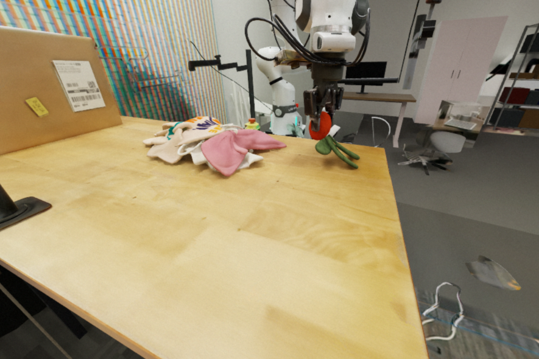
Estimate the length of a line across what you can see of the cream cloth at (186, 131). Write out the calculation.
True span ≈ 18.8 cm
Edges: (149, 156), (210, 116)
Apparent span = sqrt((210 - 149)^2 + (156 - 116)^2) = 73 px
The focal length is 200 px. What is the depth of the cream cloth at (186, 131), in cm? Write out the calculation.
Distance from the camera = focal length * true span / apparent span = 200 * 18.8 / 73 = 51.5 cm
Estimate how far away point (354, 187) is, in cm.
40.1
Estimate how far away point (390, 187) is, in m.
0.40
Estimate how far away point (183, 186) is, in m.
0.40
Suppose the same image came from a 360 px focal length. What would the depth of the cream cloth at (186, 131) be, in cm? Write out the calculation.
Distance from the camera = focal length * true span / apparent span = 360 * 18.8 / 73 = 92.7 cm
